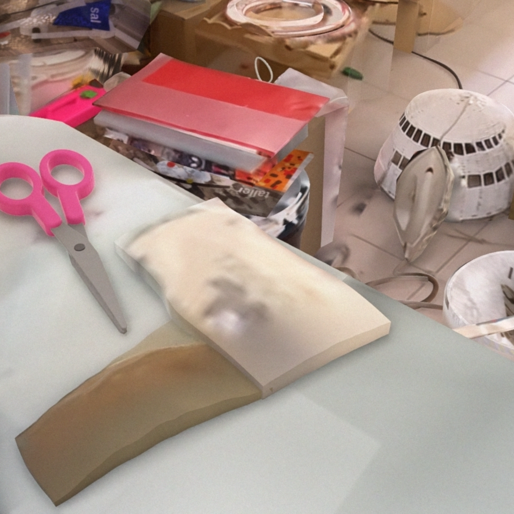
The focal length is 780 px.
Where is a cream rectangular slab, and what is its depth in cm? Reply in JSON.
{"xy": [198, 261], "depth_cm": 39.7}
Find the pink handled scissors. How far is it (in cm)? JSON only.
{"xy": [91, 269], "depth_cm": 40.7}
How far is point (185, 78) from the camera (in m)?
1.469
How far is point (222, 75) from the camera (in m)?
1.487
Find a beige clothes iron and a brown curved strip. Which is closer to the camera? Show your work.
Beige clothes iron: pixel (416, 219), depth ≈ 168.0 cm
Brown curved strip: pixel (75, 449), depth ≈ 31.6 cm
Depths: 31.6 < 168.0
Closer to the camera: brown curved strip
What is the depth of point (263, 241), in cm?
41.5
